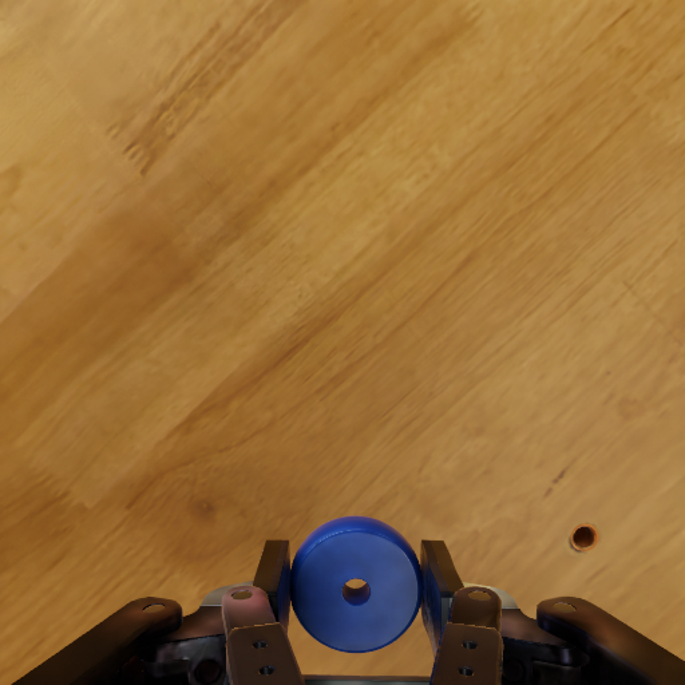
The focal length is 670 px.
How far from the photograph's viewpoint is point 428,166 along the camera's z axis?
25.6cm

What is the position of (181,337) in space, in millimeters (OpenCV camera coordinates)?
(-63, -2, 262)

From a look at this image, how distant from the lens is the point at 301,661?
27.2cm

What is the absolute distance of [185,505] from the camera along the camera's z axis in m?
0.267

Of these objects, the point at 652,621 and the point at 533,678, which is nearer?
the point at 533,678

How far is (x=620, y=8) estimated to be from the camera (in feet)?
0.826

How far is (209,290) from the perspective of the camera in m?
0.261

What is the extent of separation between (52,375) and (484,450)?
0.568 ft

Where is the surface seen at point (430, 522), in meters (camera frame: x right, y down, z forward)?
(0.035, 0.072, 0.267)

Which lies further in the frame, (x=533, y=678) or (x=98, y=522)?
(x=98, y=522)

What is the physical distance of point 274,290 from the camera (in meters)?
0.260

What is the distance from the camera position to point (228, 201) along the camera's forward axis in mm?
258

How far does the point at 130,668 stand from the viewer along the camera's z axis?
0.150 meters

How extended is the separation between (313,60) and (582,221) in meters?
0.120

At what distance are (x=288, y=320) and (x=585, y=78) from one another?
14.6 centimetres

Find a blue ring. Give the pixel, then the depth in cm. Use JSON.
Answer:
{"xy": [400, 601], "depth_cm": 18.9}

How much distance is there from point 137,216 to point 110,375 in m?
0.063
